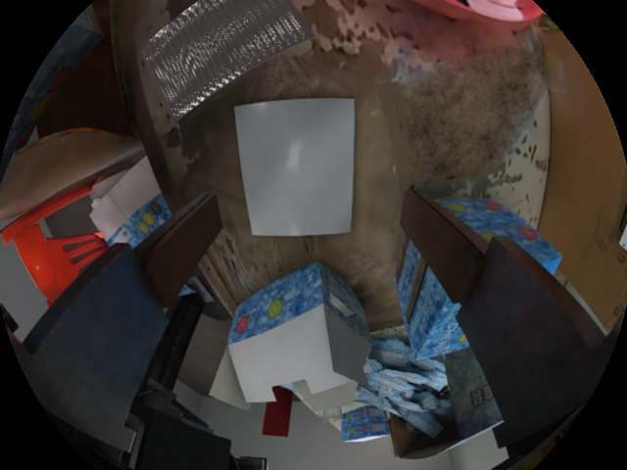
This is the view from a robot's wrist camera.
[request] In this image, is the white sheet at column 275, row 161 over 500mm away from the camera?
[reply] No
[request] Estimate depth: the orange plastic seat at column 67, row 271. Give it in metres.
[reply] Around 0.33m
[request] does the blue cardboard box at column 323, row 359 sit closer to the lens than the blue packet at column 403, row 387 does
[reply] Yes
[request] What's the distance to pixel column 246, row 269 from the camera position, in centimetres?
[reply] Around 38cm
